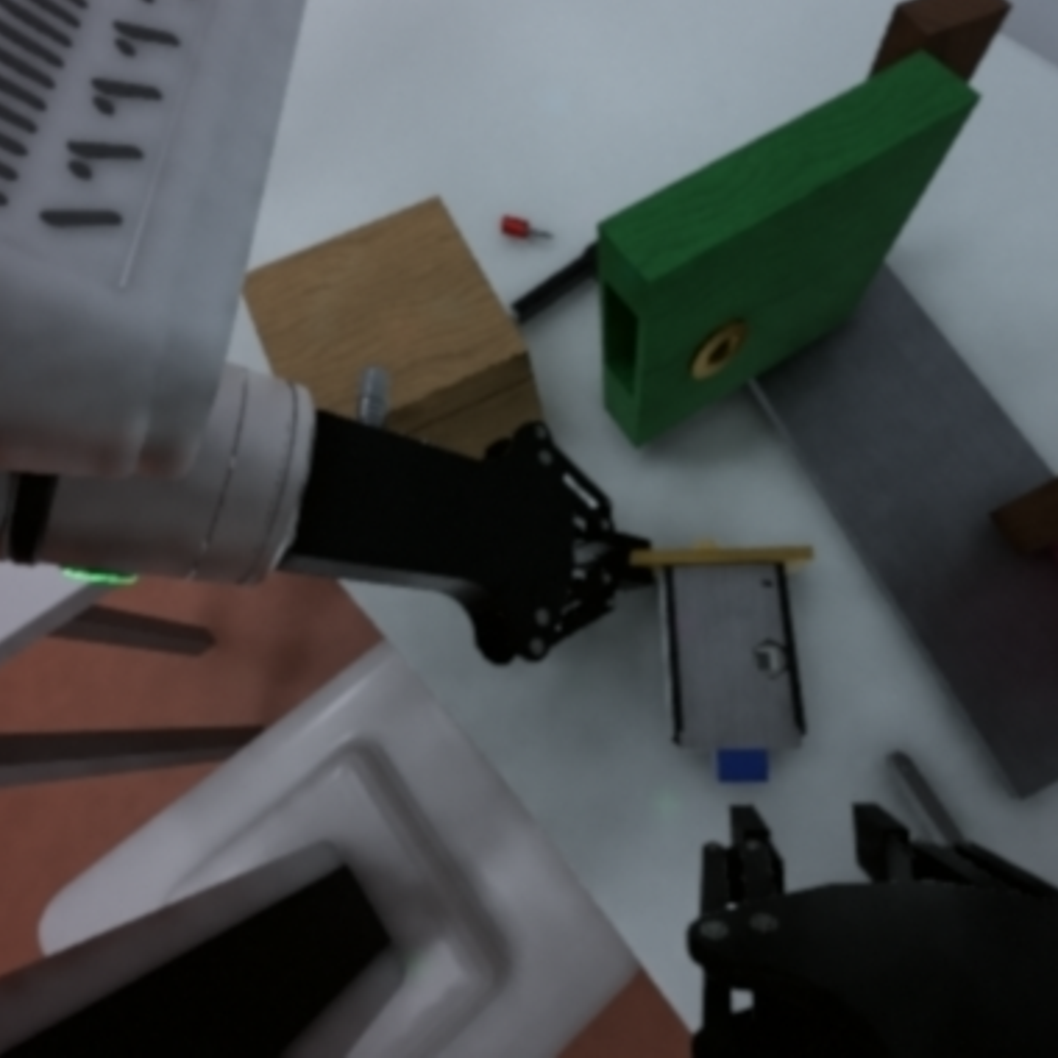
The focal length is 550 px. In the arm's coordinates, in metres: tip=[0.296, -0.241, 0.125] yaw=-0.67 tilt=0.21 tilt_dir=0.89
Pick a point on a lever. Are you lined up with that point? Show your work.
Lever: at (920, 800)
Spot straight below the gripper: (751, 800)
Error right in the image ≈ 0.065 m
Error up in the image ≈ 0.002 m
Image right, in the arm's axes = (cos(yaw), sin(yaw)) = (cos(-0.67), sin(-0.67)) = (0.784, -0.621)
Image up, in the arm's axes = (-sin(yaw), cos(yaw)) = (0.621, 0.784)
Move = error right × image right + error up × image up = 0.065 × (0.784, -0.621) + 0.002 × (0.621, 0.784) = (0.052, -0.039) m
Target = tip + move = (0.296, -0.241) + (0.052, -0.039) = (0.348, -0.280) m
Distance to move = √(0.052² + (-0.039)²) = 0.065 m
Lined up (within 0.02 m)? 0.065 ≥ 0.02, so no
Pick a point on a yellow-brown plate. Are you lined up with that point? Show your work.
Yellow-brown plate: at (783, 558)
Spot straight below the gripper: (751, 800)
Error right in the image ≈ 0.014 m
Error up in the image ≈ 0.098 m
Image right, in the arm's axes = (cos(yaw), sin(yaw)) = (cos(-0.67), sin(-0.67)) = (0.784, -0.621)
Image up, in the arm's axes = (-sin(yaw), cos(yaw)) = (0.621, 0.784)
Move = error right × image right + error up × image up = 0.014 × (0.784, -0.621) + 0.098 × (0.621, 0.784) = (0.072, 0.068) m
Target = tip + move = (0.296, -0.241) + (0.072, 0.068) = (0.368, -0.173) m
Distance to move = √(0.072² + 0.068²) = 0.099 m
Lined up (within 0.02 m)? 0.099 ≥ 0.02, so no
